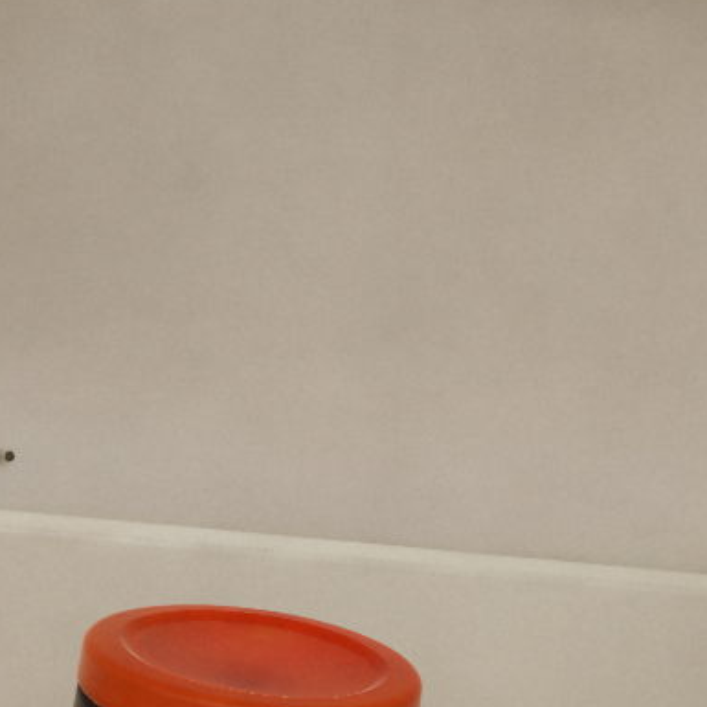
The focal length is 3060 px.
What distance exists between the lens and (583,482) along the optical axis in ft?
3.401

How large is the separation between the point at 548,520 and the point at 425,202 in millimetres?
119

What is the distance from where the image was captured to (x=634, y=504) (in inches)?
40.99

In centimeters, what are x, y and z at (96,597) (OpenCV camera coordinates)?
(-8.5, 8.0, 100.5)

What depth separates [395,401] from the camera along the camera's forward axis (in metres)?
1.021

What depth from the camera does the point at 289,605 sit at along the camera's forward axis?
1.015 meters

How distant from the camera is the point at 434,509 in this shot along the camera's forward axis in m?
1.032

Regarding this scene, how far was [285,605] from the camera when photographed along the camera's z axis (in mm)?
1015

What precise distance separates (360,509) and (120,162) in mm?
144

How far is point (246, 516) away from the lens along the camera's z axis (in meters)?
1.023

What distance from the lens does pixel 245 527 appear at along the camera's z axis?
102.4 cm

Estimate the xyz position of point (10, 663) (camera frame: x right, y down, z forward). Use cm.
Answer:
(-11.3, 10.2, 100.7)

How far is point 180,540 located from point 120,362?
6.2cm

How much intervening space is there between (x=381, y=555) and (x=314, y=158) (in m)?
0.134

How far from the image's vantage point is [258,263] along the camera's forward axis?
1.003 m

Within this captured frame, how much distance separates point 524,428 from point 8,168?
0.636ft

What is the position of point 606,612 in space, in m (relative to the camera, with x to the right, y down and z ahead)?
(0.086, 0.087, 1.031)

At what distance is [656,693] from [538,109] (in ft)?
0.668
